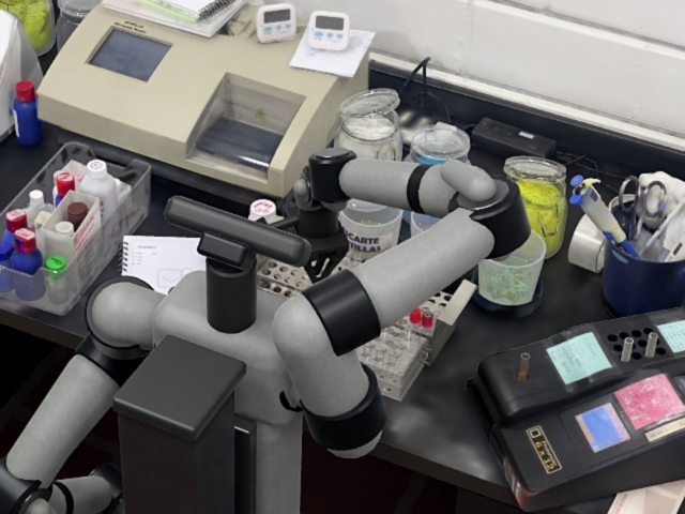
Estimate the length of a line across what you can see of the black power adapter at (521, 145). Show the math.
Real span ≈ 14.0 cm
Edge pixels: (473, 129), (552, 156)
Apparent span = √((552 − 473)² + (156 − 129)²) = 83 px
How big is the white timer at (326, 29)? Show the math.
Real span ≈ 6.4 cm
Edge pixels: (309, 28), (348, 32)
Apparent span = √((348 − 309)² + (32 − 28)²) = 39 px
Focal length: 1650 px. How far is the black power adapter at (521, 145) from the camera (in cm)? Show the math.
Distance from the camera = focal length × real span ÷ apparent span = 1650 × 14.0 ÷ 83 = 278.3 cm
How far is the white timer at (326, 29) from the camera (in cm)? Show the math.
Distance from the camera = focal length × real span ÷ apparent span = 1650 × 6.4 ÷ 39 = 270.8 cm
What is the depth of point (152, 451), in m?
1.895
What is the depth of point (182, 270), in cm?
248.4
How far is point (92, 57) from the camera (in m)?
2.664
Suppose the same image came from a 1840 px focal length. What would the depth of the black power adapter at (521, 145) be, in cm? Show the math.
Distance from the camera = focal length × real span ÷ apparent span = 1840 × 14.0 ÷ 83 = 310.4 cm
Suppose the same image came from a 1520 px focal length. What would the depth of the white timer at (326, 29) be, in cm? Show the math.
Distance from the camera = focal length × real span ÷ apparent span = 1520 × 6.4 ÷ 39 = 249.4 cm
